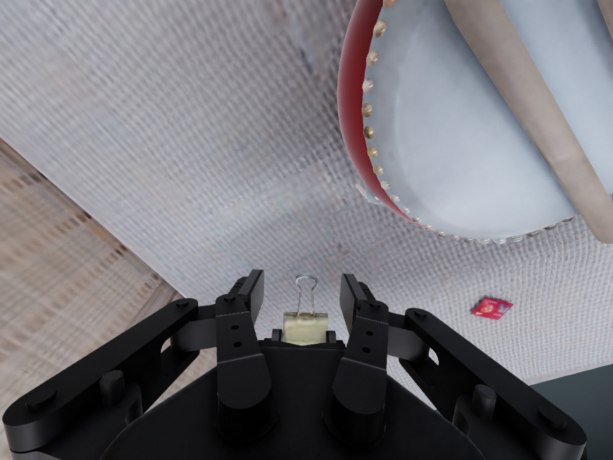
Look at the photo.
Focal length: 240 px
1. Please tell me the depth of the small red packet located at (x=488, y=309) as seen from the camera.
Its depth is about 395 mm.
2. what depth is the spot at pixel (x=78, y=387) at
62 mm from the camera.
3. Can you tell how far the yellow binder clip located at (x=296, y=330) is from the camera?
About 172 mm from the camera.
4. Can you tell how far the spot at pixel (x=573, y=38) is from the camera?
Roughly 123 mm from the viewpoint.
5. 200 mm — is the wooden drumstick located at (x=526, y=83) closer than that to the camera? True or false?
true
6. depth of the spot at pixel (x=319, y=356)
Its depth is about 79 mm.
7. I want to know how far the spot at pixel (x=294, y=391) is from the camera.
65 mm or so.
